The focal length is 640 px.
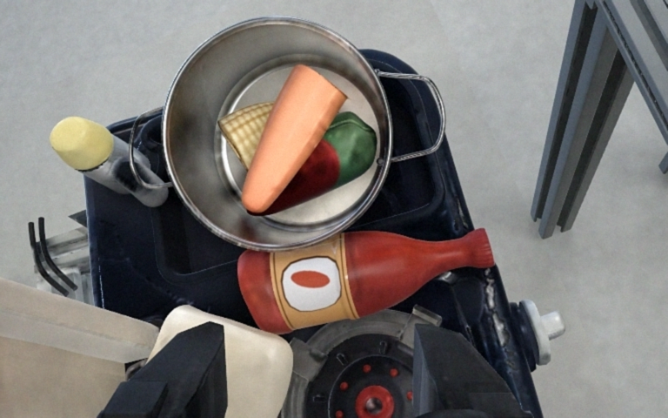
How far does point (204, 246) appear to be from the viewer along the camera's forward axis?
0.335 metres

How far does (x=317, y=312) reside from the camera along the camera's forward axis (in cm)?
25.8

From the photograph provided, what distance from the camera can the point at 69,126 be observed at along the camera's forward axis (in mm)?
283

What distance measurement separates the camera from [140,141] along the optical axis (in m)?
0.336

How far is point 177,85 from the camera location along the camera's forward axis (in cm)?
26.2

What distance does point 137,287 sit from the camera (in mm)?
310

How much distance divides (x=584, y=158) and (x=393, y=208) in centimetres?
35.4

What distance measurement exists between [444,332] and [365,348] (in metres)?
0.108

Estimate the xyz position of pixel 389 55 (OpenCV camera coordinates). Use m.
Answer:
(0.028, -0.078, 0.324)

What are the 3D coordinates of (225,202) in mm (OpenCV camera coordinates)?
(-52, -3, 309)

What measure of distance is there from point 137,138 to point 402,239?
16.0 cm

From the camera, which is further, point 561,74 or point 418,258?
point 561,74

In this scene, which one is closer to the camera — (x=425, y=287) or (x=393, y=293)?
(x=393, y=293)

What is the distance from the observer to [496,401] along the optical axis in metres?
0.137

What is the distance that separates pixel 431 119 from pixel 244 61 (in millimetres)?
93

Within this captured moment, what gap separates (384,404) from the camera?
26.1 cm

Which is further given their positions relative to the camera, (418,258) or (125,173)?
(125,173)
